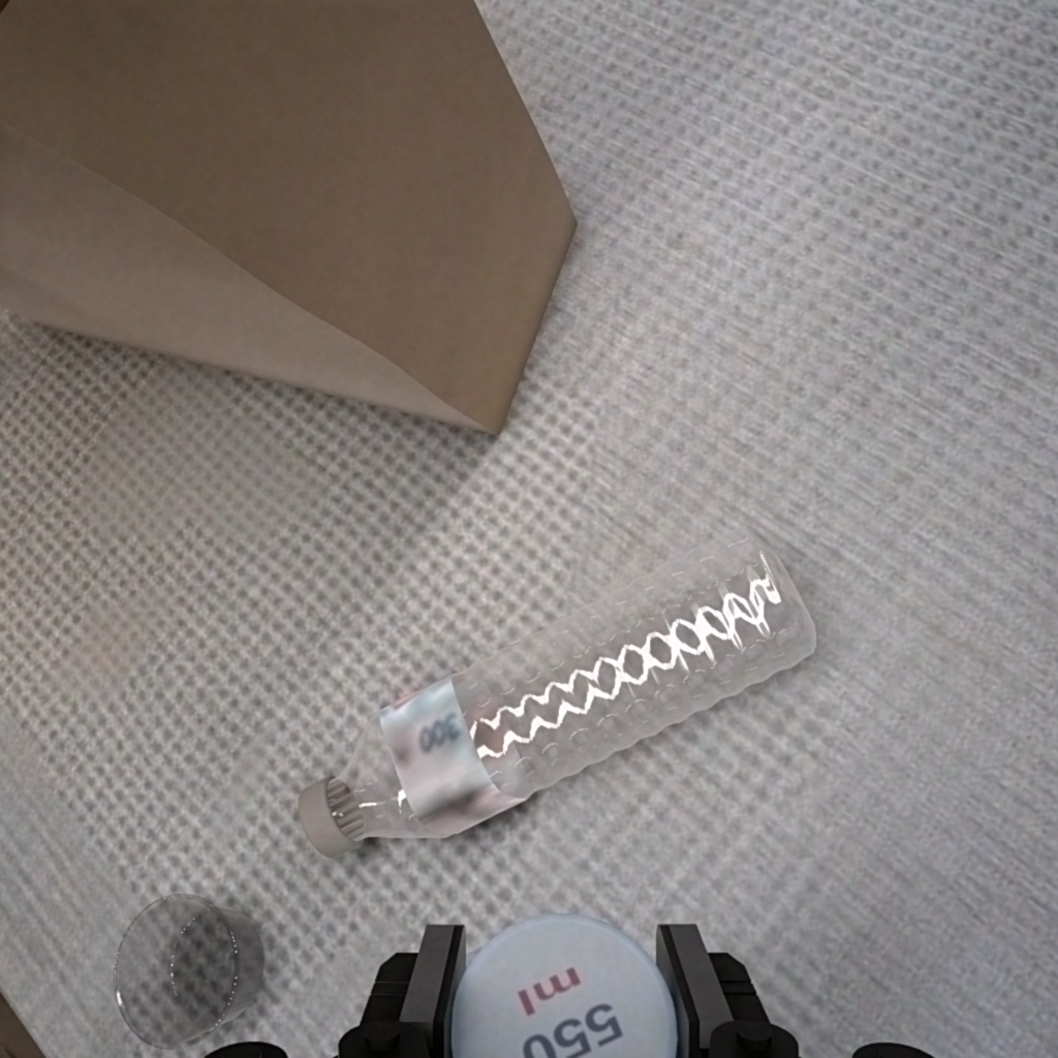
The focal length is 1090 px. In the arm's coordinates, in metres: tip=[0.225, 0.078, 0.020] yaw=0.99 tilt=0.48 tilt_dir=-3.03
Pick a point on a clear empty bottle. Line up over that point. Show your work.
Clear empty bottle: pixel (598, 706)
Where the gripper would land: (614, 972)
Offset right in the picture: about -0.039 m
Offset up in the picture: about 0.076 m
Picture right, in the arm's axes = (cos(yaw), sin(yaw)) = (cos(0.99), sin(0.99)) = (0.549, 0.836)
Picture up, in the arm's axes = (-sin(yaw), cos(yaw)) = (-0.836, 0.549)
Move = offset right * picture right + offset up * picture up = -0.039 * (0.549, 0.836) + 0.076 * (-0.836, 0.549) = (-0.085, 0.009) m
Target = tip + move = (0.225, 0.078) + (-0.085, 0.009) = (0.140, 0.087) m
Distance to move = sqrt((-0.085)^2 + 0.009^2) = 0.085 m
Lined up to begin with (within 0.02 m)? 0.085 >= 0.02, so no
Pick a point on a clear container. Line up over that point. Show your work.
Clear container: pixel (175, 1001)
Where the gripper would land: (614, 972)
Offset right in the picture: about -0.237 m
Offset up in the picture: about -0.031 m
Picture right, in the arm's axes = (cos(yaw), sin(yaw)) = (cos(0.99), sin(0.99)) = (0.549, 0.836)
Picture up, in the arm's axes = (-sin(yaw), cos(yaw)) = (-0.836, 0.549)
Move = offset right * picture right + offset up * picture up = -0.237 * (0.549, 0.836) + (-0.031) * (-0.836, 0.549) = (-0.104, -0.215) m
Target = tip + move = (0.225, 0.078) + (-0.104, -0.215) = (0.121, -0.137) m
Distance to move = sqrt((-0.104)^2 + (-0.215)^2) = 0.239 m
Lined up to begin with (within 0.02 m)? 0.239 >= 0.02, so no
